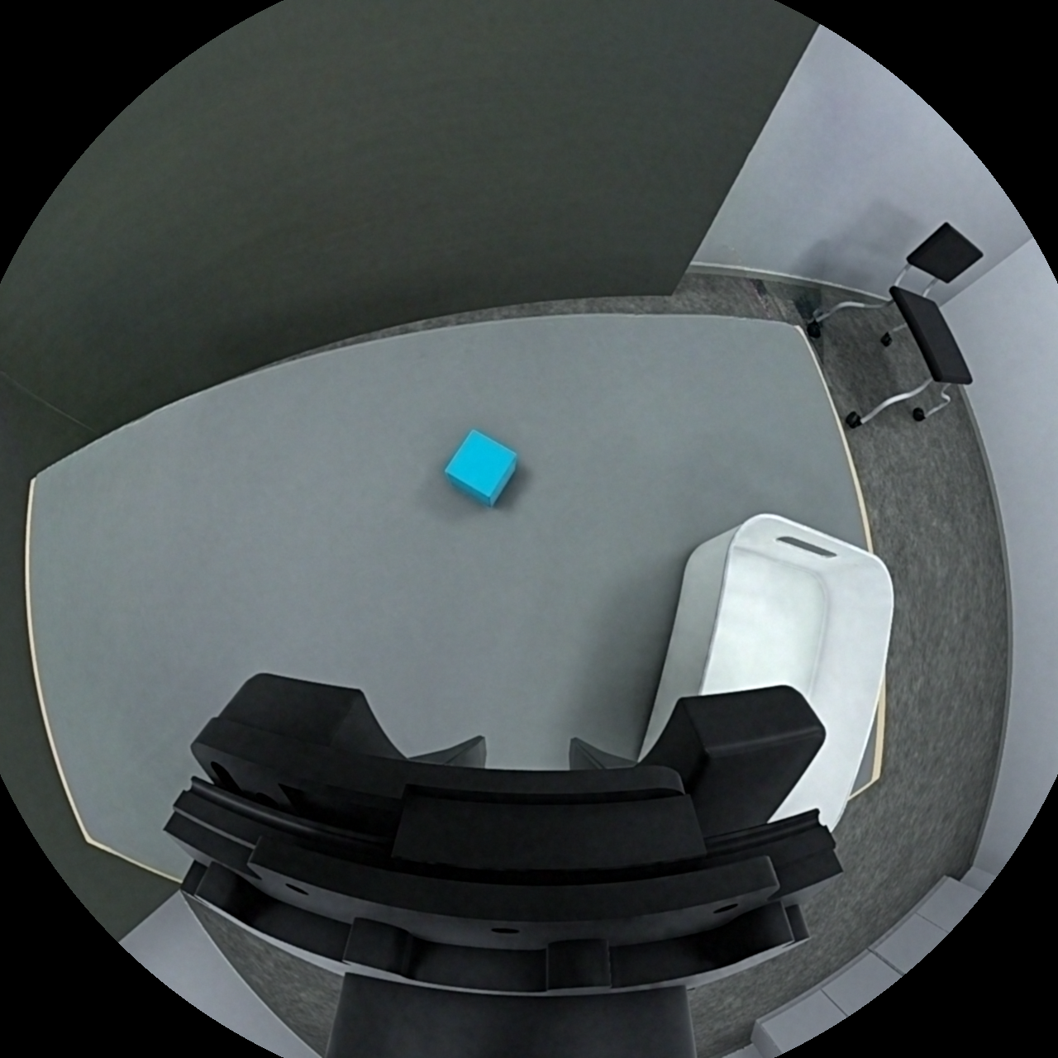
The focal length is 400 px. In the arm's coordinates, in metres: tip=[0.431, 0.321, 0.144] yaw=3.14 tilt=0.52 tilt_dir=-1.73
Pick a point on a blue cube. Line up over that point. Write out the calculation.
Blue cube: pixel (478, 455)
Spot straight below the gripper: (513, 666)
Error right in the picture ≈ -0.030 m
Error up in the picture ≈ 0.162 m
Picture right, in the arm's axes = (cos(yaw), sin(yaw)) = (cos(3.14), sin(3.14)) = (-1.000, 0.002)
Picture up, in the arm's axes = (-sin(yaw), cos(yaw)) = (-0.002, -1.000)
Move = error right × picture right + error up × picture up = -0.030 × (-1.000, 0.002) + 0.162 × (-0.002, -1.000) = (0.030, -0.162) m
New position = tip + move = (0.431, 0.321) + (0.030, -0.162) = (0.461, 0.159) m
Length of the move = √(0.030² + (-0.162)²) = 0.165 m
Already lined up (within 0.02 m)? 0.165 ≥ 0.02, so no
